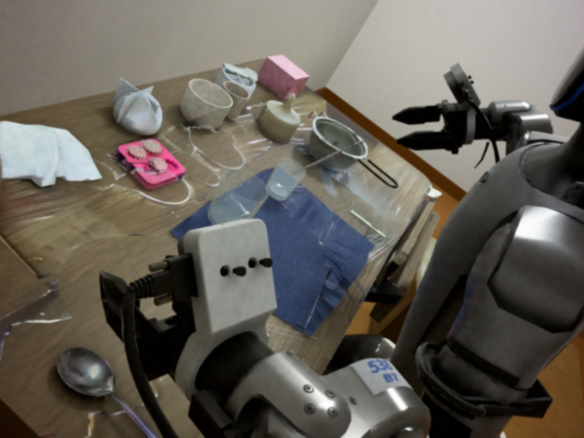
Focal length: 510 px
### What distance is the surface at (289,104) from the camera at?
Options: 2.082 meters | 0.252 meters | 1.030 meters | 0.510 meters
1.030 meters

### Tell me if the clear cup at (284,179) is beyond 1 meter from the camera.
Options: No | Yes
No

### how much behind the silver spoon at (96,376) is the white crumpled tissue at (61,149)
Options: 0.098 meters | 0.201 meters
0.201 meters

